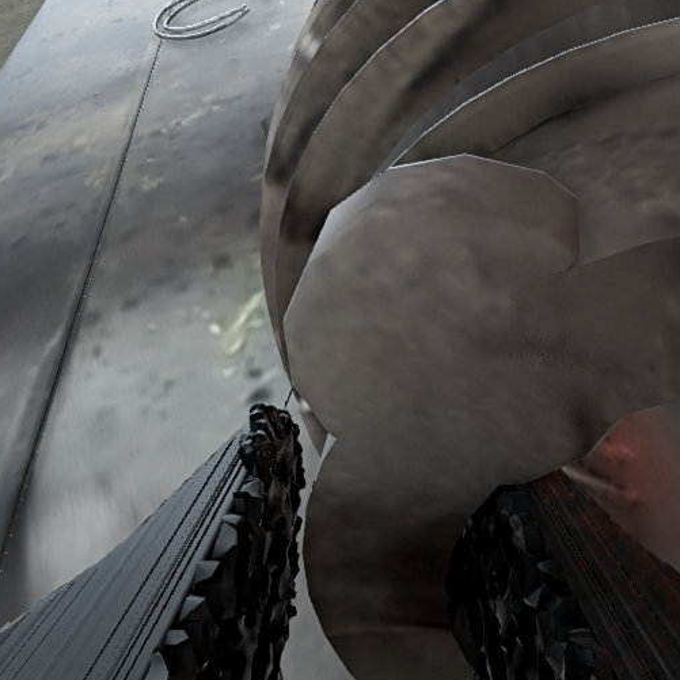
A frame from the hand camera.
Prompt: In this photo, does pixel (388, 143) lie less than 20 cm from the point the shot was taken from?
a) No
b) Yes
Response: b

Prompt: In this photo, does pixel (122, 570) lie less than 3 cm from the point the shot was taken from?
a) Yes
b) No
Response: b

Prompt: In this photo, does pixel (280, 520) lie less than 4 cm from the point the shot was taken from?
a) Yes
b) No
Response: b

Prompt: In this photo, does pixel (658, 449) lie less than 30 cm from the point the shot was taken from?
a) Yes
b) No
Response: a

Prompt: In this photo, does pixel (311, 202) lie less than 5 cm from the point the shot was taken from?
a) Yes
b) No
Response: b

